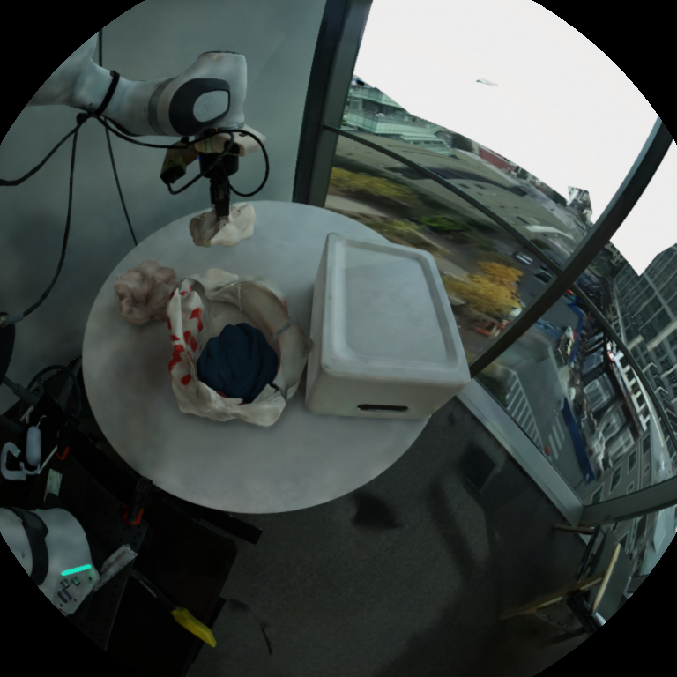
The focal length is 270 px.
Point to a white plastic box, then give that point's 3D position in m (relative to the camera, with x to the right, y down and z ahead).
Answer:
(365,338), at (0.044, -0.001, 0.438)

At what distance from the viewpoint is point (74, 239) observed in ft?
2.367

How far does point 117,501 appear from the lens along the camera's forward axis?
1.012 feet

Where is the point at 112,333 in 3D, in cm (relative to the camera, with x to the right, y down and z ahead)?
(-55.6, -1.2, 49.7)

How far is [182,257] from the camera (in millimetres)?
677

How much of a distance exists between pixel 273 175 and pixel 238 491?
1520 mm

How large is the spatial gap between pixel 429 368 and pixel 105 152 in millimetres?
1344

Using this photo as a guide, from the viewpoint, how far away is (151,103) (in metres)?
0.190

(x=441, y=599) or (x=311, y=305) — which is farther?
(x=441, y=599)

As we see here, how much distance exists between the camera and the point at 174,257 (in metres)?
0.672

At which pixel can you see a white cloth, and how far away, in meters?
(208,233), 0.474 meters

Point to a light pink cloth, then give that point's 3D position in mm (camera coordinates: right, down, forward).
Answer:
(147, 279), at (-465, -143, 530)

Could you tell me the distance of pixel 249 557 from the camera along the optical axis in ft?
2.670

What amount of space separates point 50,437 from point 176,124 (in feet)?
2.188

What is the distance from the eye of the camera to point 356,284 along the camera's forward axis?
507 millimetres

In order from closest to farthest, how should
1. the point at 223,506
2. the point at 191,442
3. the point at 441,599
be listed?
the point at 223,506, the point at 191,442, the point at 441,599

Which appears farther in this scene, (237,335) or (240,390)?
(237,335)

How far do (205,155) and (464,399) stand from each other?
1.604m

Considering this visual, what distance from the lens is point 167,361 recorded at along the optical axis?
0.498 meters

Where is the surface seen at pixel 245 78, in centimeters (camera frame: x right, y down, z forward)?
(-14.4, -40.3, 25.7)
